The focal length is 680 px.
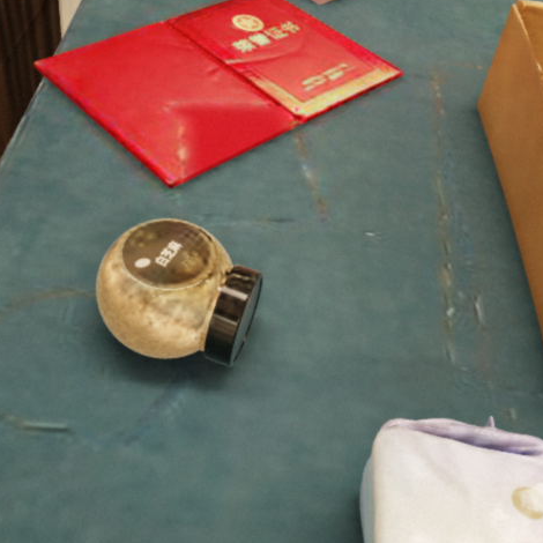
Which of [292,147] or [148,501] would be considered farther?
[292,147]

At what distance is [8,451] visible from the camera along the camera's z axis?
0.405 meters

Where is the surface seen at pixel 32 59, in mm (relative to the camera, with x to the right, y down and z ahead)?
(-439, -390, 1220)

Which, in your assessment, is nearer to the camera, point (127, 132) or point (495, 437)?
point (495, 437)

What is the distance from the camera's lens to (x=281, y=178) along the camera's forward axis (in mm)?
604

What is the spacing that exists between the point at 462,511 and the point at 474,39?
64.3 centimetres

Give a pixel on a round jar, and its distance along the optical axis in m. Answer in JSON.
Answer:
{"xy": [153, 292], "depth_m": 0.411}

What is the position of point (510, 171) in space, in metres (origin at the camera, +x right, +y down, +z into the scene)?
(0.212, -0.089, 0.618)

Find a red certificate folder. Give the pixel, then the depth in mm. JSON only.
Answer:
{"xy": [205, 83], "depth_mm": 673}

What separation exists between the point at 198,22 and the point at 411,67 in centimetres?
24.3

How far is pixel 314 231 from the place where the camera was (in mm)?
566

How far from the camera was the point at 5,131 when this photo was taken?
123.5 centimetres

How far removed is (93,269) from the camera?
0.506 m

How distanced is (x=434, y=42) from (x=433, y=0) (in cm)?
10.6

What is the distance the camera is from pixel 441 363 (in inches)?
19.51

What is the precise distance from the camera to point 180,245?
438 millimetres

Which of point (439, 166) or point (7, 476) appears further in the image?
point (439, 166)

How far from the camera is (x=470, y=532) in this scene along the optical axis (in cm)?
32.0

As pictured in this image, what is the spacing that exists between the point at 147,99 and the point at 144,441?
351mm
